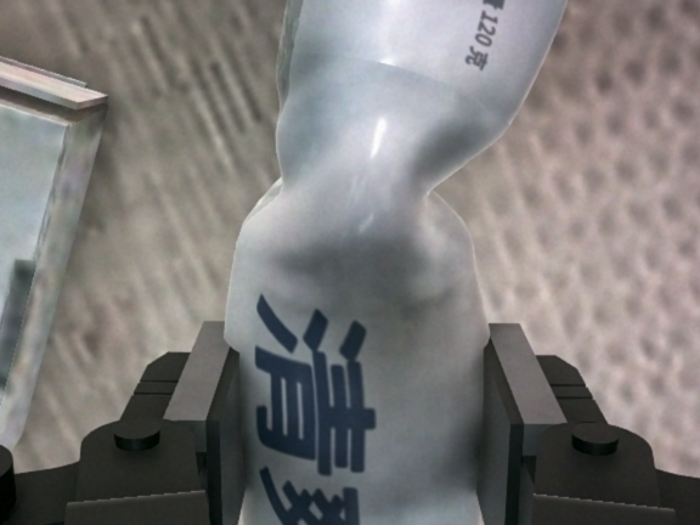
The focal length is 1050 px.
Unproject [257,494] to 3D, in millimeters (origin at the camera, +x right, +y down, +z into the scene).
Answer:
(-13, 32, 147)

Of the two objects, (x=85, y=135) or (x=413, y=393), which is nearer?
(x=413, y=393)

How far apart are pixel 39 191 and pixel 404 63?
118mm

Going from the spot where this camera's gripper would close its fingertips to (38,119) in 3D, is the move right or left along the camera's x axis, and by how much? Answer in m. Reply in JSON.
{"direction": "left", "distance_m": 0.065}

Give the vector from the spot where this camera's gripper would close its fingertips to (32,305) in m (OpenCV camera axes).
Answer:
(-0.072, -0.010, 0.080)

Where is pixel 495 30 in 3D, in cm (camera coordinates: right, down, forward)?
(1.8, -2.9, 13.1)

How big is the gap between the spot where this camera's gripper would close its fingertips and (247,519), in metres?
0.024

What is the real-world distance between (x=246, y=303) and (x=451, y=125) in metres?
0.036

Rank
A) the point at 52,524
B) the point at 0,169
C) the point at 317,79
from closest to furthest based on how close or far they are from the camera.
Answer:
the point at 52,524
the point at 317,79
the point at 0,169

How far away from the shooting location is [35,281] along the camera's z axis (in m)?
0.228

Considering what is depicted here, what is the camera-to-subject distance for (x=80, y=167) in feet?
0.785

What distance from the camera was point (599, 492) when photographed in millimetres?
103

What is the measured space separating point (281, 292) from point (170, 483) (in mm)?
34

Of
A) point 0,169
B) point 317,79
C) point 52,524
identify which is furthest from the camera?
point 0,169

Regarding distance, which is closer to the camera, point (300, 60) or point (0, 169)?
point (300, 60)

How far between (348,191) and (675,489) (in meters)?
0.049

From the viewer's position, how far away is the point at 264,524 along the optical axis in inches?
5.87

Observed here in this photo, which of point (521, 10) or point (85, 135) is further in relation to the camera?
point (85, 135)

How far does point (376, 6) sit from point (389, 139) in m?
0.018

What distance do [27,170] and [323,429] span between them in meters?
0.110

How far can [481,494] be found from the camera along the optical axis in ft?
0.471

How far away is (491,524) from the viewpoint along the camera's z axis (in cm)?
13.5

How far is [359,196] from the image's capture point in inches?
4.69

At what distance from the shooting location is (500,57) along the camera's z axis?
0.131 metres

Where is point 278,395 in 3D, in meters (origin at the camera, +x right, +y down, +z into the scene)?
(-0.009, 0.017, 0.136)

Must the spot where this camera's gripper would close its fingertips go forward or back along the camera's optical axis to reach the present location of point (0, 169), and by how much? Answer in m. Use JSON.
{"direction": "forward", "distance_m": 0.062}

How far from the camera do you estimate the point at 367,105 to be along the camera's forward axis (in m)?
0.122
